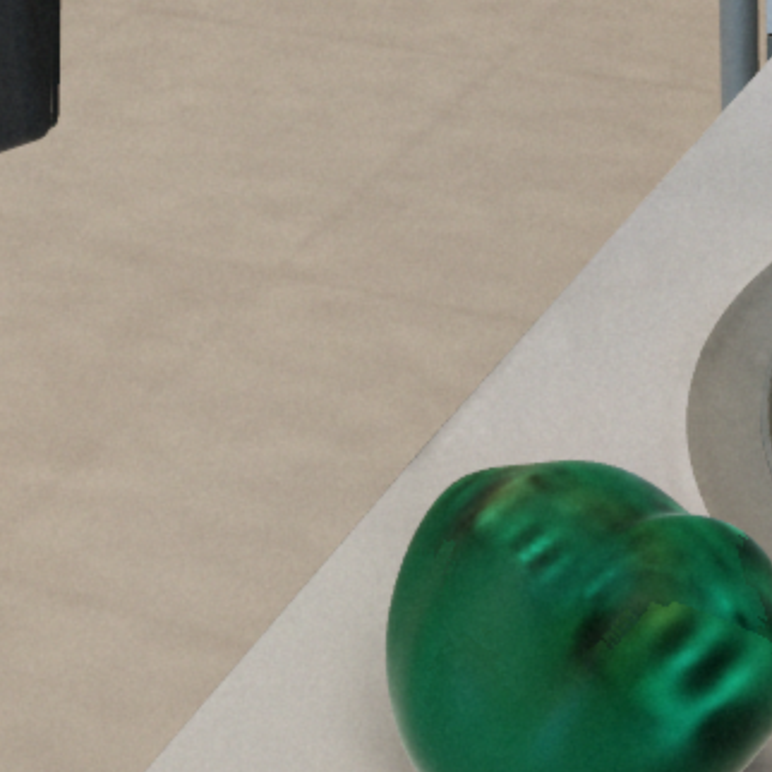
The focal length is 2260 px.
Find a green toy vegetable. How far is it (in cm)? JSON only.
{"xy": [571, 595], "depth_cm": 24.2}
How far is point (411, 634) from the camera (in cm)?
25.0
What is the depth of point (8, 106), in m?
0.210
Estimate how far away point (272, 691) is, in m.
0.289
